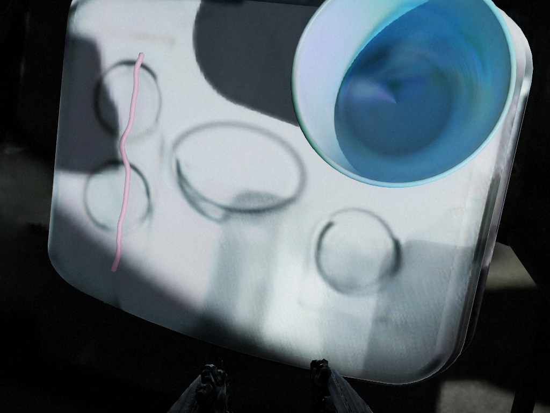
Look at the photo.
the spot at (478,90)/the light blue plastic cup @ (380,107) farther from lens - The light blue plastic cup @ (380,107)
nearest to cam (the spot at (548,260)|the pink wire @ (133,97)) - The pink wire @ (133,97)
lens-to-spot at (443,283) distance - 25 centimeters
the spot at (70,107) camera depth - 29 centimeters
viewer distance to the spot at (294,359) - 28 centimeters
